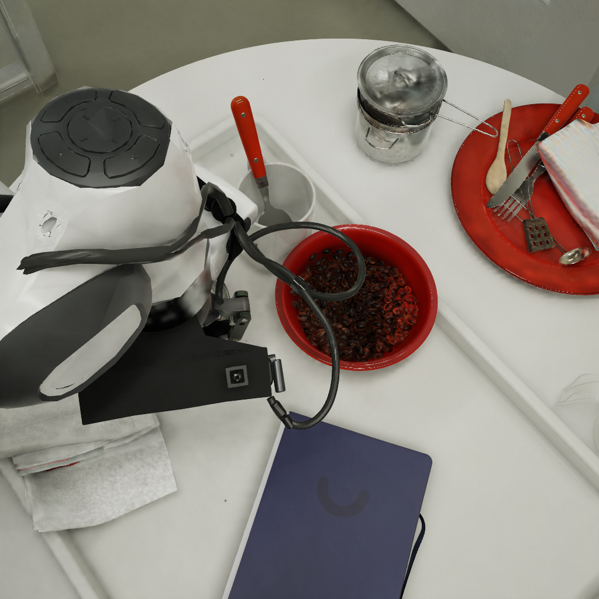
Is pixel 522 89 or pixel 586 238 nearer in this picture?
pixel 586 238

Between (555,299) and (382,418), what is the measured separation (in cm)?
24.0

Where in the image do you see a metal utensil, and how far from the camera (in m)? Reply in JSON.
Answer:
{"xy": [559, 117], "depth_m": 0.847}

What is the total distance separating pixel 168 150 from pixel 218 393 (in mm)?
188

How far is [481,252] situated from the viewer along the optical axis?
0.802 meters

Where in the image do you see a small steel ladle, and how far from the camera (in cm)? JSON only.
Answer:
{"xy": [571, 260], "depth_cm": 79.3}

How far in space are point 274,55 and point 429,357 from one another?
45.1 cm

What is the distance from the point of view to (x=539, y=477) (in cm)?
69.3

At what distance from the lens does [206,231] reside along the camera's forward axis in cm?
44.5

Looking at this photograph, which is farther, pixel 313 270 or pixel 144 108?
pixel 313 270

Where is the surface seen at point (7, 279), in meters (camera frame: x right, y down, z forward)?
(-0.144, -0.010, 0.349)

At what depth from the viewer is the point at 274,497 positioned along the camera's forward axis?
2.157ft

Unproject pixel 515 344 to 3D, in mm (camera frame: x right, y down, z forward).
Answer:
(231, 48, 756)

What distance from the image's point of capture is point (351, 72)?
91.0 cm

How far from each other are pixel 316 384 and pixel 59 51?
151.7cm

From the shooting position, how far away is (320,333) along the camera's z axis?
0.716m

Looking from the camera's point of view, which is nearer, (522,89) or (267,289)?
(267,289)

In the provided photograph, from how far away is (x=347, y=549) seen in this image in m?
0.640

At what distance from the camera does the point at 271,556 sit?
63.6 cm
